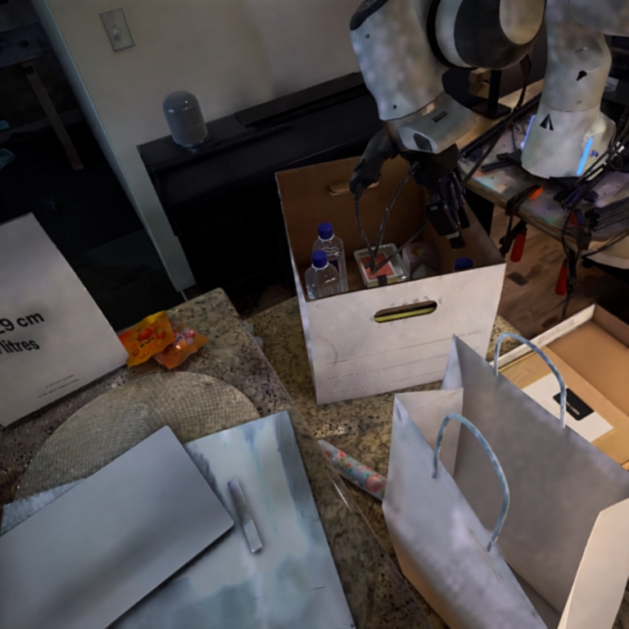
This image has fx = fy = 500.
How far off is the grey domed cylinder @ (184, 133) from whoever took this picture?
68.8 inches
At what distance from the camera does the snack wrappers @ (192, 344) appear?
34.7 inches
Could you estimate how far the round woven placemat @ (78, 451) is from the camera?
30.5 inches
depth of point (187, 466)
28.2 inches
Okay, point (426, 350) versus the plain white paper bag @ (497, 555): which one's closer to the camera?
the plain white paper bag @ (497, 555)
